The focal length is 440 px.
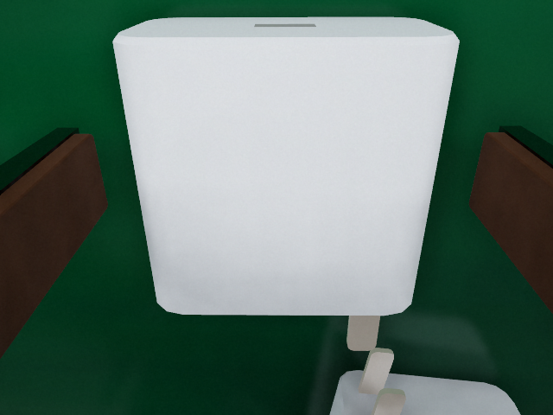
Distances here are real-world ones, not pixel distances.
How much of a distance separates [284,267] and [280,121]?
2.6 cm

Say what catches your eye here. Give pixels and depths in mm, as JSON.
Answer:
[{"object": "white charger", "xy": [331, 163], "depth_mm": 68}]

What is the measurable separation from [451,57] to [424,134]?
0.037 feet

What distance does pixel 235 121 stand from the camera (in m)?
0.065

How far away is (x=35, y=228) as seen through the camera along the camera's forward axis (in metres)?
0.060

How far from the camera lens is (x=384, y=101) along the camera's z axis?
0.209 feet

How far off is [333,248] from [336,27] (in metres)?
0.036

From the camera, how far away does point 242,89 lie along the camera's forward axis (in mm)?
63

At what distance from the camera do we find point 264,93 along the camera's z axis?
0.208 feet

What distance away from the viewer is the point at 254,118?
2.56 inches

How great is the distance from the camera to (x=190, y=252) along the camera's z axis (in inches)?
3.02

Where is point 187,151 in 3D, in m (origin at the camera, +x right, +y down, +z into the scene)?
(-0.014, -0.009, 0.068)

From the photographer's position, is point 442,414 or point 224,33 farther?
point 442,414

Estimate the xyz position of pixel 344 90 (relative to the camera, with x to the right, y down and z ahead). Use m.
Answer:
(0.010, -0.017, 0.063)

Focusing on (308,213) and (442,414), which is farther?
(442,414)

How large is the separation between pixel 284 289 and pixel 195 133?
32mm

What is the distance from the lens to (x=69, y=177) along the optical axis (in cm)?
7.0
